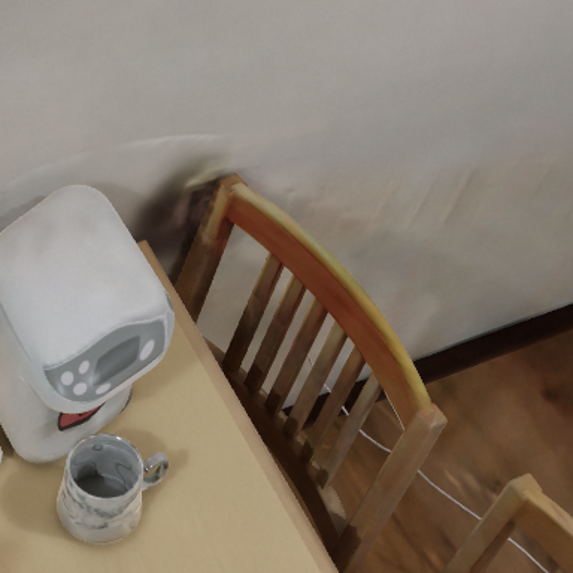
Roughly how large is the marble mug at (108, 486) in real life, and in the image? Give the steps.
Physical span ≈ 13.6 cm
Opposite edges: (88, 542), (126, 440)
Apparent span = √((126 - 88)² + (542 - 440)²) = 109 px
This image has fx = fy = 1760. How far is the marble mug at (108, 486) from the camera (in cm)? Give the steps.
Distance = focal length × physical span / apparent span = 1760 × 13.6 / 109 = 219.6 cm
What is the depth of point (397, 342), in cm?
228.4
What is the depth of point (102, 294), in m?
2.10
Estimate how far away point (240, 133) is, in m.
2.36
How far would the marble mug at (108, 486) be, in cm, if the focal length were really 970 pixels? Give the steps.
Distance = focal length × physical span / apparent span = 970 × 13.6 / 109 = 121.0 cm
